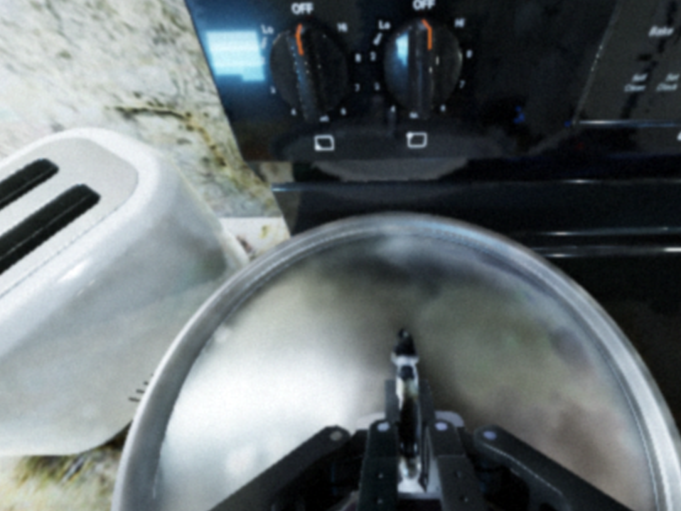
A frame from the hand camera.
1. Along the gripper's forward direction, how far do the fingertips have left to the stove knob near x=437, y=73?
5.4 centimetres.
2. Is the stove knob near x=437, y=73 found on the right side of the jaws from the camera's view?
Yes.
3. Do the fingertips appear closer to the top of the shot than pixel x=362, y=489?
Yes.
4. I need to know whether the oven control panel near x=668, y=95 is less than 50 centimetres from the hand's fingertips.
Yes.
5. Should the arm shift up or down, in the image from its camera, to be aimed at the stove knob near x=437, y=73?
Up.
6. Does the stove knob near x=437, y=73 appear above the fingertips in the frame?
Yes.
